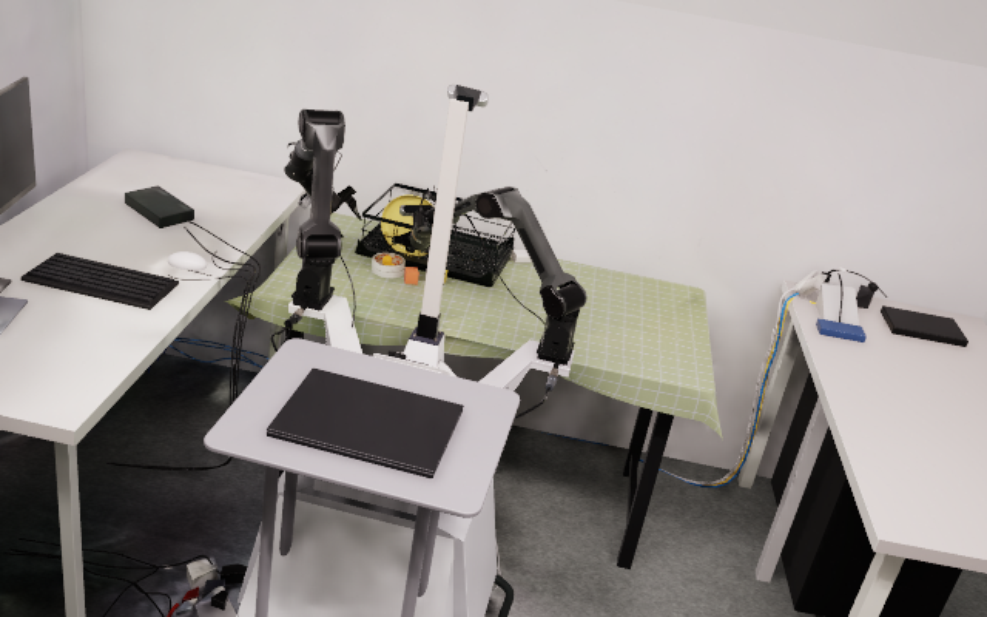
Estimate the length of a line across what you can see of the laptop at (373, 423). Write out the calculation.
True size ~ 31.9 cm
Edge pixels: (287, 401), (448, 442)
Size in the image = sqrt((448 - 287)**2 + (442 - 401)**2) = 166 px
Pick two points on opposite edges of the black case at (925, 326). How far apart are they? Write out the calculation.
True size ~ 22.3 cm
Edge pixels: (883, 319), (963, 333)
Size in the image = sqrt((963 - 883)**2 + (333 - 319)**2) = 81 px
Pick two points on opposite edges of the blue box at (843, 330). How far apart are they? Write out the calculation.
True size ~ 13.7 cm
Edge pixels: (816, 326), (866, 335)
Size in the image = sqrt((866 - 816)**2 + (335 - 326)**2) = 51 px
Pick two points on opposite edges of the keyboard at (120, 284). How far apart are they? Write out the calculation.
True size ~ 31.7 cm
Edge pixels: (37, 266), (166, 295)
Size in the image = sqrt((166 - 37)**2 + (295 - 266)**2) = 132 px
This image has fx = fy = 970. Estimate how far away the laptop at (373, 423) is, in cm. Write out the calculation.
Distance from the camera = focal length * true size / size in the image = 970 * 31.9 / 166 = 186.4 cm
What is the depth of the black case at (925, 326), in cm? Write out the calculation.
Distance from the camera = focal length * true size / size in the image = 970 * 22.3 / 81 = 267.0 cm
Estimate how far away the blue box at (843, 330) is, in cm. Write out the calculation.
Distance from the camera = focal length * true size / size in the image = 970 * 13.7 / 51 = 260.6 cm
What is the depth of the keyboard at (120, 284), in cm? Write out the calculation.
Distance from the camera = focal length * true size / size in the image = 970 * 31.7 / 132 = 232.9 cm
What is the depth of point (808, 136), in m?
2.776
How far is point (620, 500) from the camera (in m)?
3.075
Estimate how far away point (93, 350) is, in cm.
205.8
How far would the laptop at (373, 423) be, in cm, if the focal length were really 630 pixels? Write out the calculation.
Distance from the camera = focal length * true size / size in the image = 630 * 31.9 / 166 = 121.1 cm
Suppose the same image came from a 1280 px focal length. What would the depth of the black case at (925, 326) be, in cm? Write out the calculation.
Distance from the camera = focal length * true size / size in the image = 1280 * 22.3 / 81 = 352.4 cm
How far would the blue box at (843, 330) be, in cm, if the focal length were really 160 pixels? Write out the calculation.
Distance from the camera = focal length * true size / size in the image = 160 * 13.7 / 51 = 43.0 cm
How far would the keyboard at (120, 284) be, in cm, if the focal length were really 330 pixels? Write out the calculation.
Distance from the camera = focal length * true size / size in the image = 330 * 31.7 / 132 = 79.2 cm
